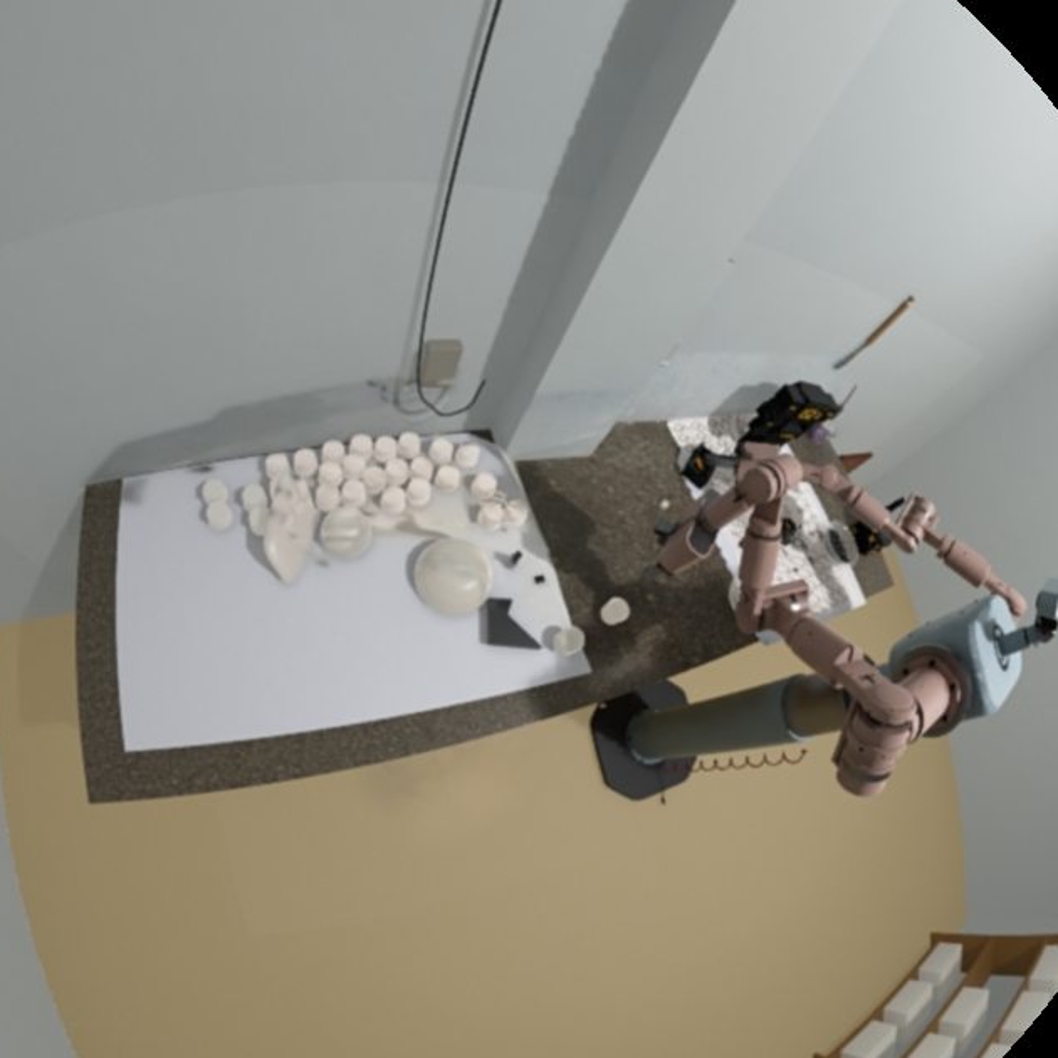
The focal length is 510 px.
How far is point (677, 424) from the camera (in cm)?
134.8
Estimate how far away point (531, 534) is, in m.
1.094
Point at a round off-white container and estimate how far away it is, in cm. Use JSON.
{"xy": [351, 541], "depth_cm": 94.4}
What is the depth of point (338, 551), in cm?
95.9
